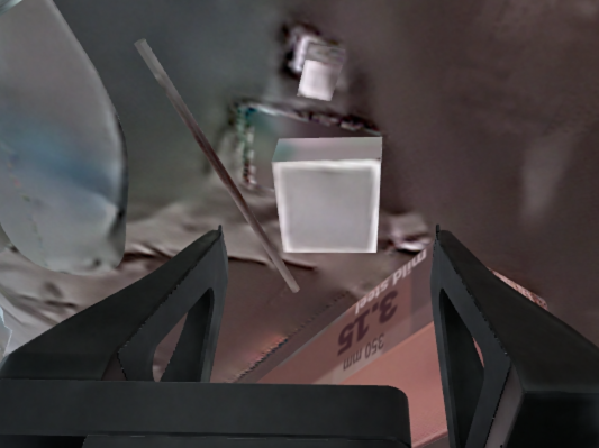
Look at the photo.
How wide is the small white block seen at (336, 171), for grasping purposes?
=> 3.5 centimeters.
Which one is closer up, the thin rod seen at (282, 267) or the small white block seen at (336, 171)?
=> The small white block.
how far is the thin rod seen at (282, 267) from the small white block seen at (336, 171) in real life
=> 6.8 centimeters.
